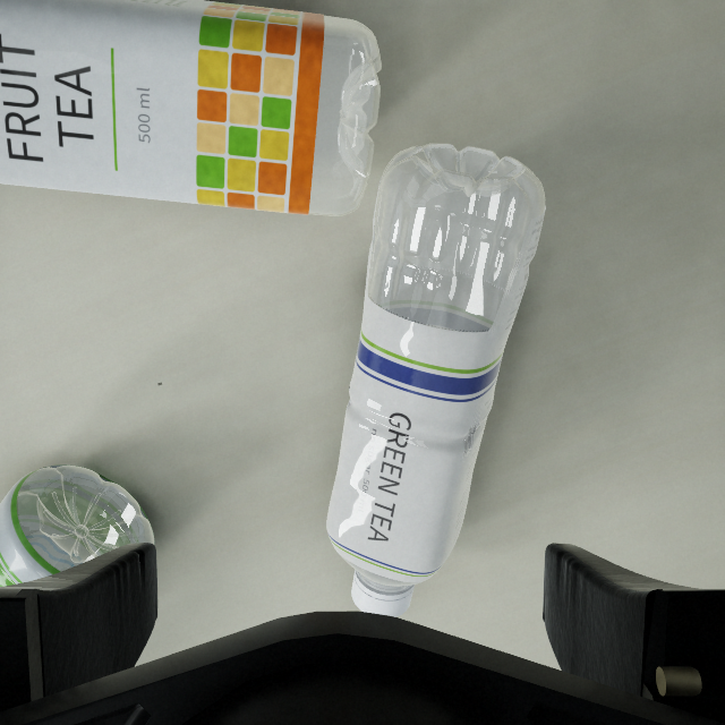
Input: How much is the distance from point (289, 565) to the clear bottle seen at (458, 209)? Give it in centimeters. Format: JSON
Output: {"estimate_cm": 23.3}
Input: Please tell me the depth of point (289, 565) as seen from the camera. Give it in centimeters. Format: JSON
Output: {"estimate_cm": 41.8}
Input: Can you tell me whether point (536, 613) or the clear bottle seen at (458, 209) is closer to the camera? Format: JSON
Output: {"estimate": "clear bottle seen at (458, 209)"}
